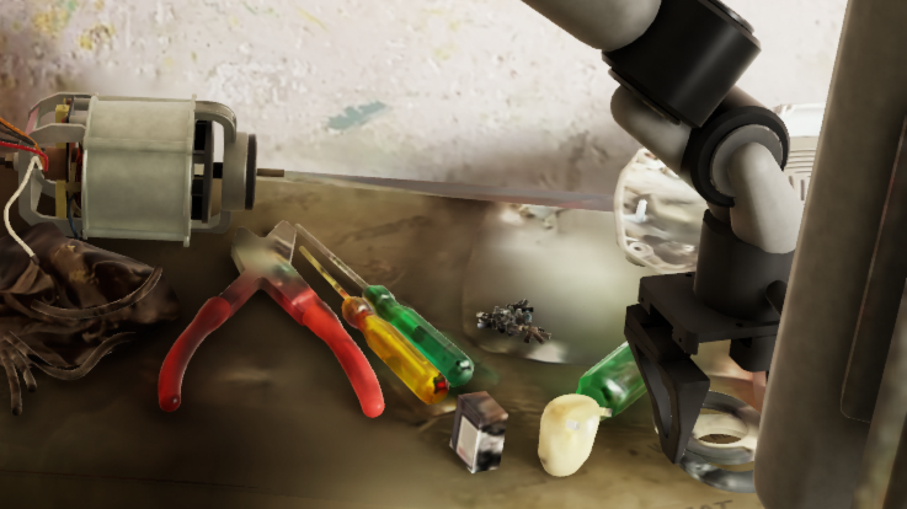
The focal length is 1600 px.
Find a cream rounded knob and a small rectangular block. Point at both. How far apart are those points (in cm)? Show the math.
Cream rounded knob: at (571, 435), depth ≈ 91.9 cm
Small rectangular block: at (485, 433), depth ≈ 92.0 cm
Offset in the image plane ≈ 4.9 cm
Depth offset = 92.0 - 91.9 = 0.1 cm
Distance = √(offset in the image plane² + depth offset²) = √(4.9² + 0.1²) = 4.9 cm
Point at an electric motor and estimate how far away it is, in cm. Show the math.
Pixel: (147, 188)
Edges: (131, 238), (133, 97)
Apparent span = √((133 - 131)² + (238 - 97)²) = 141 px
True span ≈ 10.1 cm
Depth = focal length × true span / apparent span = 1600 × 10.1 / 141 = 114.6 cm
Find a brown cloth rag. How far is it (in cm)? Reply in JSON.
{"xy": [69, 328], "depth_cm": 102.7}
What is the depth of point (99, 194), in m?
1.104
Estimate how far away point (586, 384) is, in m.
0.977
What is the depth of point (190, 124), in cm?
111.0
